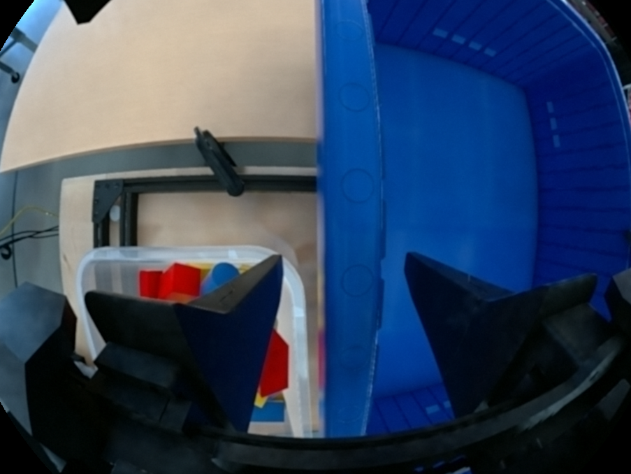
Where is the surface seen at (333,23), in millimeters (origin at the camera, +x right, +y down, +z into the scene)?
(7, -79, 68)

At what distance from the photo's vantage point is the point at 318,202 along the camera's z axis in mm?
88

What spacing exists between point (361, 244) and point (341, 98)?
48 mm

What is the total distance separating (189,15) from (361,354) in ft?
1.72

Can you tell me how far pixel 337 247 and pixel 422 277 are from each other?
39 millimetres

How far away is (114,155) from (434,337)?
60.22 inches

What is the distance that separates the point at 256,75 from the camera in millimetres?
289

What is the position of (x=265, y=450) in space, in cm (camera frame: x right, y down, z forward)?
(-0.7, 2.9, 2.5)

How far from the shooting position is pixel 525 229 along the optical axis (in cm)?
31.4

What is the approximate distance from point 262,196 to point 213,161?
7.5 centimetres

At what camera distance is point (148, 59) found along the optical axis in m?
0.27

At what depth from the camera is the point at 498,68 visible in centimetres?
25.6

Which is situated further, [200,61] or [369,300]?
[200,61]

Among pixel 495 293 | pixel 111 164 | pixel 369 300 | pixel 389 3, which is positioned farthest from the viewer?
pixel 111 164

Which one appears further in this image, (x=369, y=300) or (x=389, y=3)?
(x=389, y=3)

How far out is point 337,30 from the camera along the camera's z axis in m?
0.07

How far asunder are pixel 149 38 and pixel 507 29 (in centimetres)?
55.1

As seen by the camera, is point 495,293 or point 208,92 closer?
point 495,293

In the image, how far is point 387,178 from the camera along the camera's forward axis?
280 millimetres

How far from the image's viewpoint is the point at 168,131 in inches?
11.03

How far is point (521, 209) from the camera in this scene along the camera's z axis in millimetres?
309

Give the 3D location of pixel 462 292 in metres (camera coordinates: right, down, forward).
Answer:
(0.044, 0.017, 0.064)

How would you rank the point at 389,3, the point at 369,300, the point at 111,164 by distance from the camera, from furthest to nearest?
1. the point at 111,164
2. the point at 389,3
3. the point at 369,300
